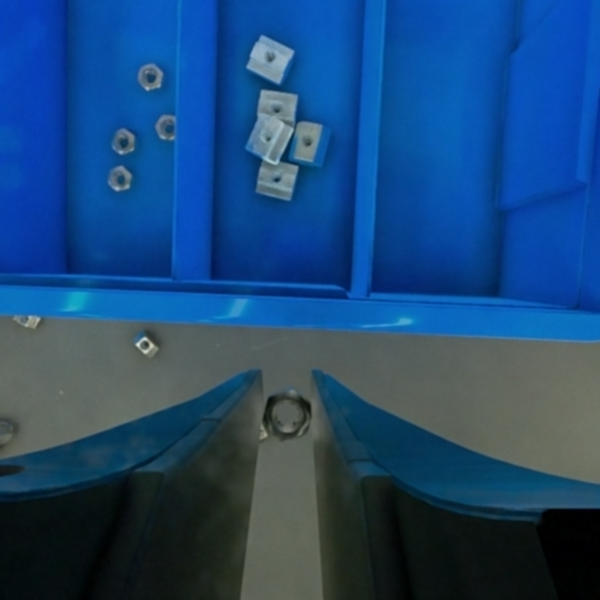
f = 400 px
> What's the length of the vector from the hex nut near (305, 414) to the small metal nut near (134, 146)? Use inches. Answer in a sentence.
distance from the hex nut near (305, 414) to the small metal nut near (134, 146) is roughly 7.3 inches
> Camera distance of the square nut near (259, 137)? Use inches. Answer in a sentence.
The range from the camera to the square nut near (259, 137) is 8.1 inches.
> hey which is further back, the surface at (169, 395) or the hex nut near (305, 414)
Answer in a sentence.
Between the surface at (169, 395) and the hex nut near (305, 414), the greater distance from the camera belongs to the surface at (169, 395).
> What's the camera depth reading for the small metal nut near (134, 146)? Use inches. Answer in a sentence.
The small metal nut near (134, 146) has a depth from the camera of 8.7 inches.
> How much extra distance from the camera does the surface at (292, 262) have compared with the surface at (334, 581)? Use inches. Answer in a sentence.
Relative to the surface at (334, 581), the surface at (292, 262) is further back by 6.7 inches.
